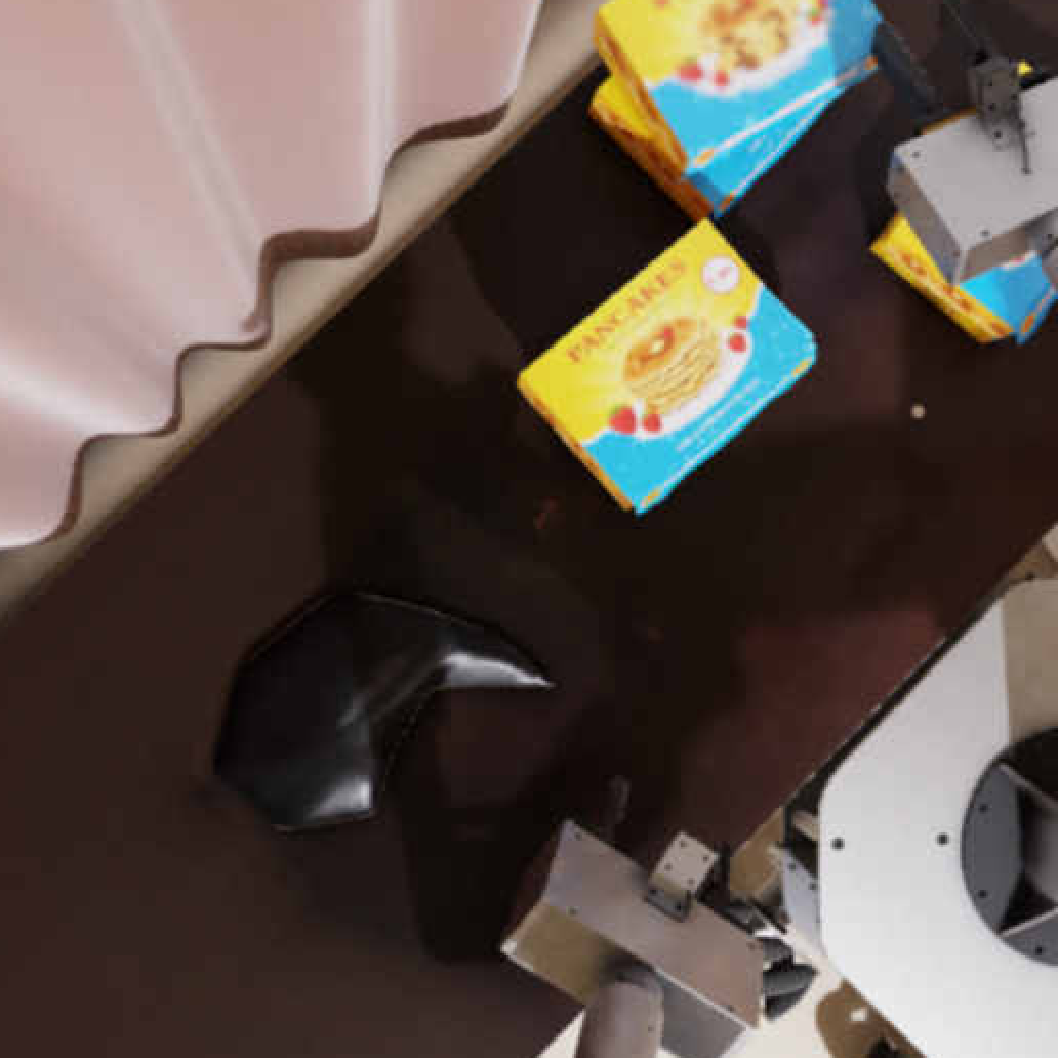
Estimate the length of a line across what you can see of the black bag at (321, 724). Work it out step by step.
Actual span ≈ 20.0 cm
Opposite edges: (231, 789), (463, 623)
Apparent span = sqrt((463 - 231)^2 + (789 - 623)^2) = 285 px
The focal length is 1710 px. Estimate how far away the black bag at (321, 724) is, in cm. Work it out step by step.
Distance from the camera = focal length * actual span / apparent span = 1710 * 20.0 / 285 = 120.0 cm
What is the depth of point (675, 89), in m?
1.127
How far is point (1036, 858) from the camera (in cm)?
169.2
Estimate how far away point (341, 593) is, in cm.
121.9
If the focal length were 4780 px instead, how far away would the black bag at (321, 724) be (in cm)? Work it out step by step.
Distance from the camera = focal length * actual span / apparent span = 4780 * 20.0 / 285 = 335.4 cm
